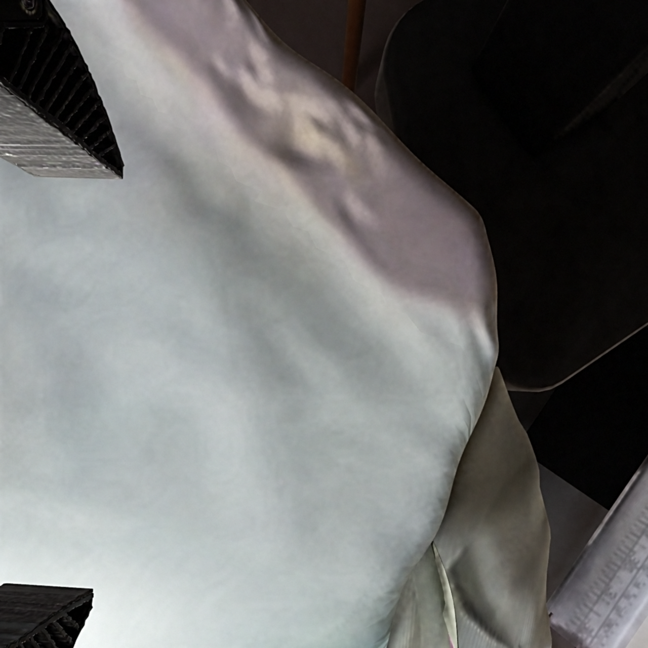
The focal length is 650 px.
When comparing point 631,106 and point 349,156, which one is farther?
point 631,106

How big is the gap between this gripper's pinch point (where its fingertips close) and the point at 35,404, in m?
0.10

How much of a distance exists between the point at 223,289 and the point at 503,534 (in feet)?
0.55

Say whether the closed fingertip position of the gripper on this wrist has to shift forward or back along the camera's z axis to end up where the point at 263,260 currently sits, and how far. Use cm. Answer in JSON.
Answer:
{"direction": "forward", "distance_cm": 8.8}

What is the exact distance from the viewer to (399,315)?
28.1 centimetres

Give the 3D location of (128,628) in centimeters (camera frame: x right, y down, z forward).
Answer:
(-8.0, 12.5, 26.6)

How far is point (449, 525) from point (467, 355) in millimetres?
76

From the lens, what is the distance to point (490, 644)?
0.995 feet

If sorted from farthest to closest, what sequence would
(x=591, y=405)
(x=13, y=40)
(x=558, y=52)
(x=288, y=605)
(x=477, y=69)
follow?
(x=591, y=405) > (x=477, y=69) > (x=558, y=52) > (x=288, y=605) > (x=13, y=40)

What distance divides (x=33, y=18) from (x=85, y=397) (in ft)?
0.57

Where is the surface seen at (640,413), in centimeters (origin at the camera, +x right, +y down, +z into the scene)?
(53.0, 15.0, 108.3)

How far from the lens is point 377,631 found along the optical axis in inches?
10.61

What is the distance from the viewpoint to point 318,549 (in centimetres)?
27.1

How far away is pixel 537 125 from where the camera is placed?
34.49 inches

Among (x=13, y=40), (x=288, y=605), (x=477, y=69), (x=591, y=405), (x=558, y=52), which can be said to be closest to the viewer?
(x=13, y=40)

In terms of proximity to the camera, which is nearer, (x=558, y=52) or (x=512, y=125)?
(x=558, y=52)

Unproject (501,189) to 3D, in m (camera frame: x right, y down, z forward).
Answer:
(0.258, -0.195, 0.938)

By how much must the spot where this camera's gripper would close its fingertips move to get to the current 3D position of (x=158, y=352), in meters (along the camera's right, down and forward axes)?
(-0.006, -0.004, 0.083)

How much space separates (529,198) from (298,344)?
29.66 inches

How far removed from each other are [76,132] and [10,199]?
14.8 centimetres

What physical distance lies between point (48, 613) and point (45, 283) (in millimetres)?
167

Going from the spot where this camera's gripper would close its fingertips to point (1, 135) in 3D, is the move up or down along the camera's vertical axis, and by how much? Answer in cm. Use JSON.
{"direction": "up", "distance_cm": 5.9}

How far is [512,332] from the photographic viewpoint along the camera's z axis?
92.0 centimetres

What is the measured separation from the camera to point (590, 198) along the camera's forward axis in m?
0.94

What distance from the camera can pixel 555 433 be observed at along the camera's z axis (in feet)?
3.61

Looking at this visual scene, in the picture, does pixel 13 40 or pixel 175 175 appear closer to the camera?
pixel 13 40

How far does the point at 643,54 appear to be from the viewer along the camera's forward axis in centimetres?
66.6
